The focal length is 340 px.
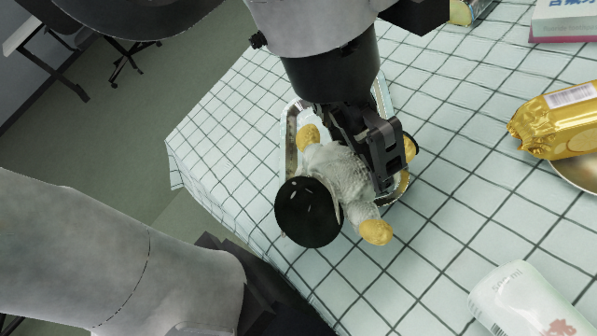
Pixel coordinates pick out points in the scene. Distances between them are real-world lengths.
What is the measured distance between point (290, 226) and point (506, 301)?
186 millimetres

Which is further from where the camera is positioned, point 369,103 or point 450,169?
point 450,169

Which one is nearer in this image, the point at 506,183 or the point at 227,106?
the point at 506,183

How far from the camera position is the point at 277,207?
34.9 cm

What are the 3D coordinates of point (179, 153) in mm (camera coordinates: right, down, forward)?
(-247, -30, 714)

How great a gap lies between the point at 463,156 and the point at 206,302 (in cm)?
33.5

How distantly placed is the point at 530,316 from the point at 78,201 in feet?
1.205

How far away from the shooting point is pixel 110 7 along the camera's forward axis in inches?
5.89

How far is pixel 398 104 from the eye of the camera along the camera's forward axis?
492 mm

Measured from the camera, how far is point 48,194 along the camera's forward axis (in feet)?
0.868

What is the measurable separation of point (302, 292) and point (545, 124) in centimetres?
30.7

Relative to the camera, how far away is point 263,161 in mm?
569

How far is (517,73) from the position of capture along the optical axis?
42.4cm

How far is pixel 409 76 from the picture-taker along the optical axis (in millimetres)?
509

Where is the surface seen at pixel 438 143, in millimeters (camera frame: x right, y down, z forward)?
(174, -31, 426)

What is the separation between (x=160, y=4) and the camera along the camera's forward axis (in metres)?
0.152

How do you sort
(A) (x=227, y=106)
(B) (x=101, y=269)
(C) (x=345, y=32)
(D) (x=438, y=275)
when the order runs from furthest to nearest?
(A) (x=227, y=106), (D) (x=438, y=275), (B) (x=101, y=269), (C) (x=345, y=32)

